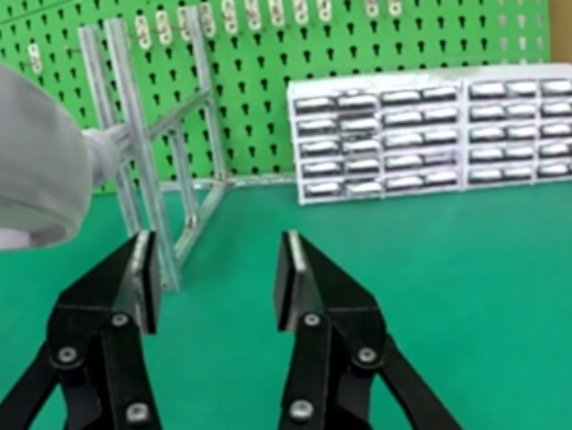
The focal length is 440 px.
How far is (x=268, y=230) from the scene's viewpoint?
79.2cm

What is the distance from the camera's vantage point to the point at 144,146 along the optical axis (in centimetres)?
54.4

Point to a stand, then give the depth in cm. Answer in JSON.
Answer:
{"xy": [114, 159], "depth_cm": 45.8}

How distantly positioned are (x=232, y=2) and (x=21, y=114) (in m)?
0.831

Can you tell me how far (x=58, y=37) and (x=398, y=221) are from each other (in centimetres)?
86.1

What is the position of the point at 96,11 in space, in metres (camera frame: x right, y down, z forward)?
(-0.420, -0.466, 0.857)

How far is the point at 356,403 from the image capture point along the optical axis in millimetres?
85

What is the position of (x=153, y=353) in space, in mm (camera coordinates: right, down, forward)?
(-163, 178, 522)

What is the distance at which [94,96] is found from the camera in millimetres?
517

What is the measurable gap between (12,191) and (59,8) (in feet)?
3.184

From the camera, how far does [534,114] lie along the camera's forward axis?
2.502ft

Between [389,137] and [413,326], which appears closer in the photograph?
[413,326]

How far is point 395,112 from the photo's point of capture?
78.1cm

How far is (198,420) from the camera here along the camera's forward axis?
423 millimetres

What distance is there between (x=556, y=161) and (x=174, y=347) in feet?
2.638

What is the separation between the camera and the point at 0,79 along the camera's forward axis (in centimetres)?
11.5

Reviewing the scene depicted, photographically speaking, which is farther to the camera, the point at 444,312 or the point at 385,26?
the point at 385,26

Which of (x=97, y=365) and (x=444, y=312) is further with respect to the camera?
(x=444, y=312)
